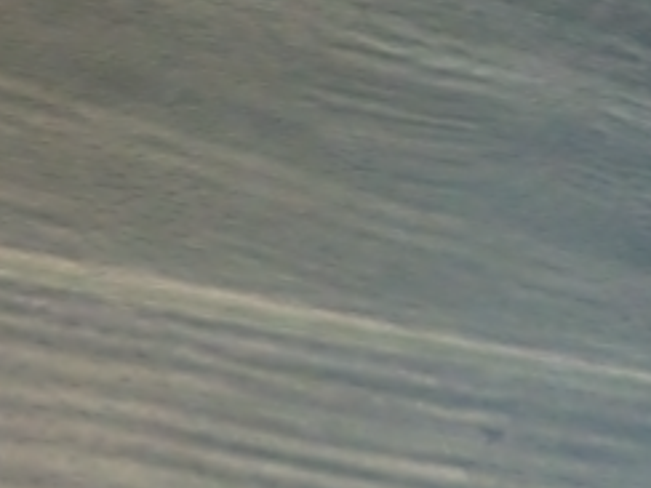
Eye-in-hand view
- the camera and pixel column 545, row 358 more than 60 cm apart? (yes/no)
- No.
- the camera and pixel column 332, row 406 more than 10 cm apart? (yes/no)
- Yes.
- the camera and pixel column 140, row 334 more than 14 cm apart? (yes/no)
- Yes.
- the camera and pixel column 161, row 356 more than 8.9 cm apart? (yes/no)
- Yes.
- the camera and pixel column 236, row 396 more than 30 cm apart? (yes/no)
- No.
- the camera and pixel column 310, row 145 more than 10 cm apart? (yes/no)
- Yes.
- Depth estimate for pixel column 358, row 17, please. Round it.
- 22 cm.
